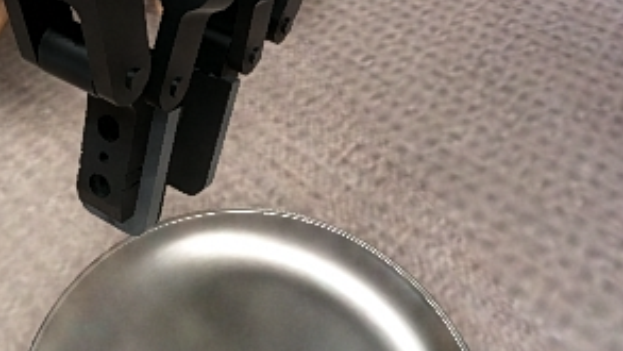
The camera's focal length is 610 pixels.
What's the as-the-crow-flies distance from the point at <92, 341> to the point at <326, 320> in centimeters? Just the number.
7.9
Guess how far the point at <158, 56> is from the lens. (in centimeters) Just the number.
12.2
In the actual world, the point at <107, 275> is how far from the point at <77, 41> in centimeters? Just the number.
11.9
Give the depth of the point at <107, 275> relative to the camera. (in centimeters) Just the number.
20.6
